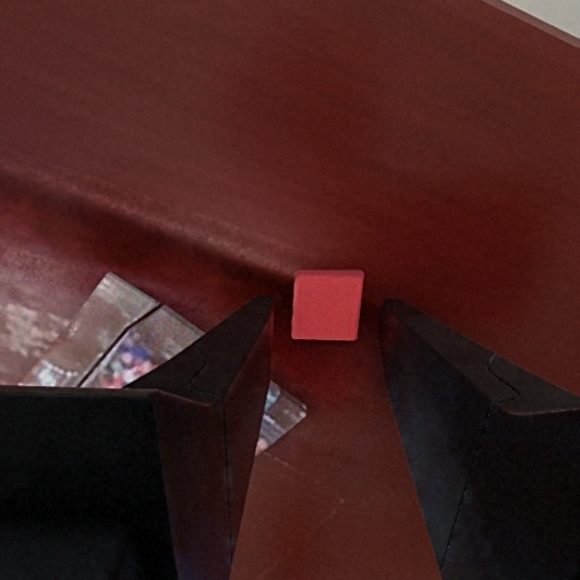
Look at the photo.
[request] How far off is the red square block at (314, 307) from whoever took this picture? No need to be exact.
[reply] 4 in
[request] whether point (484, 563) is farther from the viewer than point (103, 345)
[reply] No
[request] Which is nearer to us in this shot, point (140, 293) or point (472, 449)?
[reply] Point (472, 449)
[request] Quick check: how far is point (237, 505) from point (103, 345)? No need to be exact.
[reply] 2 in
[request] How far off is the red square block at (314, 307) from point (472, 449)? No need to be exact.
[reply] 2 in
